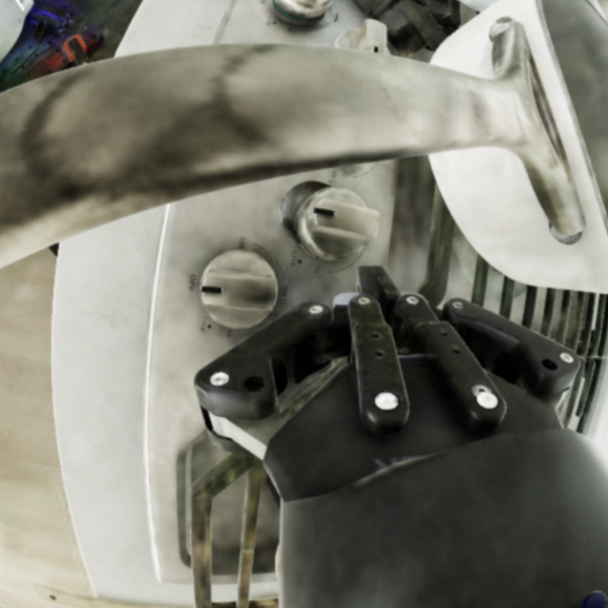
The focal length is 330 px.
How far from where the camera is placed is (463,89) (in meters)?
0.07

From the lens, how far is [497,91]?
72 mm

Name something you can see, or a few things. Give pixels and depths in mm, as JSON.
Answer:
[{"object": "white saucepan", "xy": [564, 147], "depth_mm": 88}, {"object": "stove grate", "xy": [200, 539], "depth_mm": 166}]

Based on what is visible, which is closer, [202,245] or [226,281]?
[226,281]

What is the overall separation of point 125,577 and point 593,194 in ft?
1.35

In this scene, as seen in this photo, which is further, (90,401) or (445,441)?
(90,401)

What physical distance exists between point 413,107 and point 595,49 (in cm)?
25.7

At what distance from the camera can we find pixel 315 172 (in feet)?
0.66

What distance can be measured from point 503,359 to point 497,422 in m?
0.06

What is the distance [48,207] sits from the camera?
0.105ft

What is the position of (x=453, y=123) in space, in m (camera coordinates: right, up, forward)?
(0.034, 0.041, 0.063)

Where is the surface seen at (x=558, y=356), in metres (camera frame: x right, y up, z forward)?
(0.085, -0.018, 0.089)

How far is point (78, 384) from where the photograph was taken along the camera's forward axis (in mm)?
182

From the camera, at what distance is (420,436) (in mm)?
72

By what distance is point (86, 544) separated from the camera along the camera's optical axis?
0.19 m

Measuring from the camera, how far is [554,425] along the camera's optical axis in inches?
2.67

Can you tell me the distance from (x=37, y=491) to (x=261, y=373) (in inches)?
64.02
